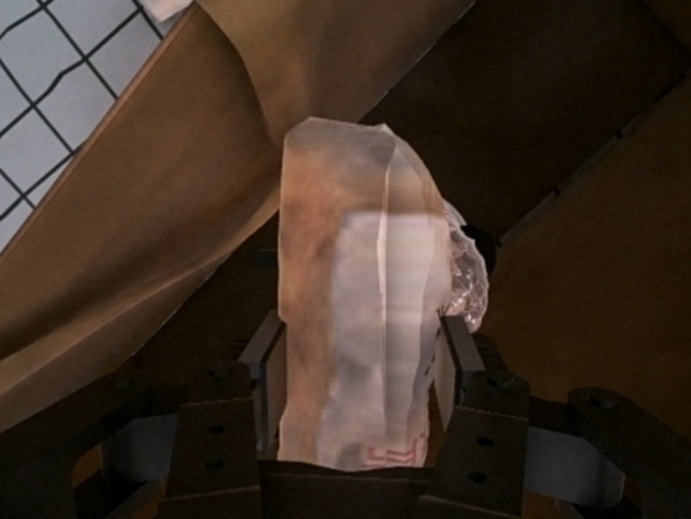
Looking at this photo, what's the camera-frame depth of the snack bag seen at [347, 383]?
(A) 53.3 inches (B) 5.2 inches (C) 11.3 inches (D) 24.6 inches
(B) 5.2 inches
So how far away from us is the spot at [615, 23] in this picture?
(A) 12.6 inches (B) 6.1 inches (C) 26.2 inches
(A) 12.6 inches
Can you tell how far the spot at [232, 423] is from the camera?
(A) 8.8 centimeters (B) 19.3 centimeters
(A) 8.8 centimeters
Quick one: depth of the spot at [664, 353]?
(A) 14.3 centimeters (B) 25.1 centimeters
(A) 14.3 centimeters
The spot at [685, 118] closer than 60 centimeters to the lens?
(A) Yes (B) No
(A) Yes
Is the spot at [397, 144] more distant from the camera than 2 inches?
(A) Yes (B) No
(A) Yes
